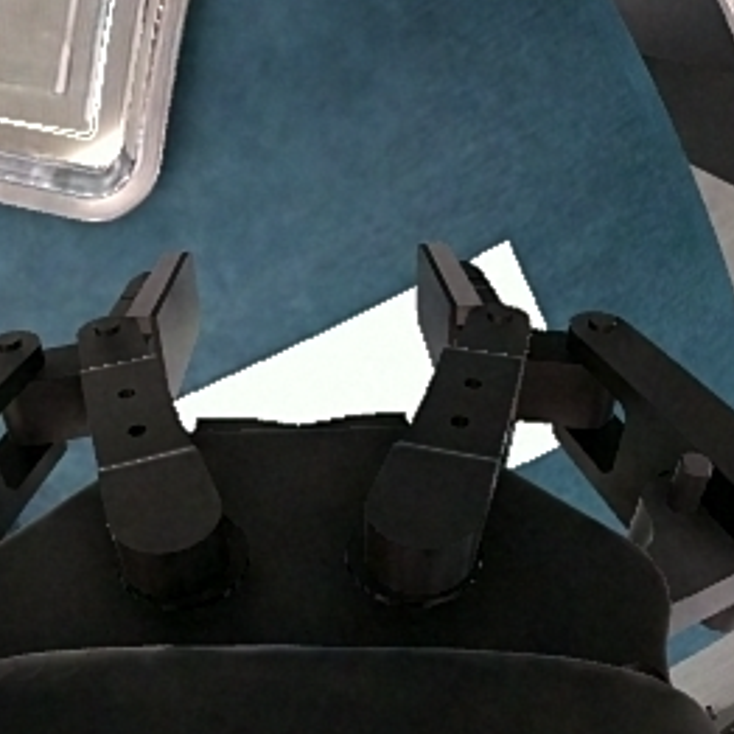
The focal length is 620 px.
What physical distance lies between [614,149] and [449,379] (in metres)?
0.26

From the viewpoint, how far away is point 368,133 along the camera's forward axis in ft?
0.90

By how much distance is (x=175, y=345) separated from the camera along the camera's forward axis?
0.425ft

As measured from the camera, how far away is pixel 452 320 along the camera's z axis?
0.396 ft

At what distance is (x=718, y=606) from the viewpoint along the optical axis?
73mm

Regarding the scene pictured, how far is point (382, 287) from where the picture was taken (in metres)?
0.32

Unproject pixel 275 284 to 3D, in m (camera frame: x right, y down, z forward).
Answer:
(-0.046, -0.042, 0.312)

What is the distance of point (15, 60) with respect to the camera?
0.768ft

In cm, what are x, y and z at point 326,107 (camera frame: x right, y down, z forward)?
(-1.8, -11.7, 26.6)

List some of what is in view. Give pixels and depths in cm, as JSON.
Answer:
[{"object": "metal tray", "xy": [37, 40], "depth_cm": 23.1}]

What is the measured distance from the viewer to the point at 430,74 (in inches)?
10.27

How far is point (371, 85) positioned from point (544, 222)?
0.374 ft

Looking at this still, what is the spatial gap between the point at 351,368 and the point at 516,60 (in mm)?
181

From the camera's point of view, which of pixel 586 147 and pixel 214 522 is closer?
pixel 214 522

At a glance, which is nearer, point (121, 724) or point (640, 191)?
point (121, 724)

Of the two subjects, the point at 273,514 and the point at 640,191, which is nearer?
the point at 273,514

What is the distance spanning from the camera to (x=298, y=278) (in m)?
0.31

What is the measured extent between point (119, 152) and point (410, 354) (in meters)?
0.18
